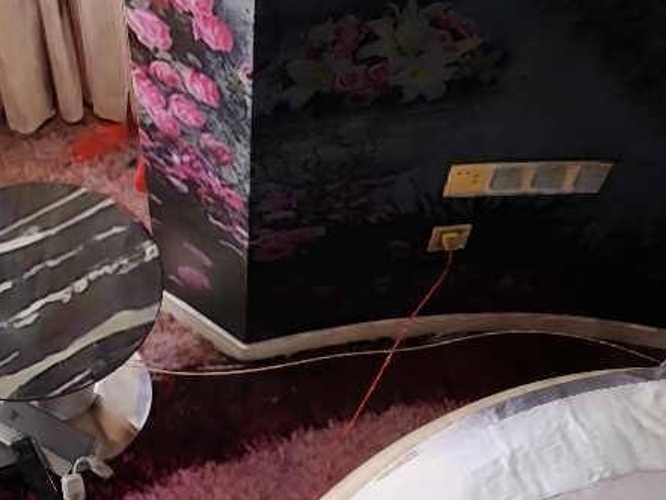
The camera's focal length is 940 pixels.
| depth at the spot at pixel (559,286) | 2.29 m |
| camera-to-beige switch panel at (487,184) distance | 1.91 m |
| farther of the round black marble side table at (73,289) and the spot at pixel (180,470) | the spot at pixel (180,470) |
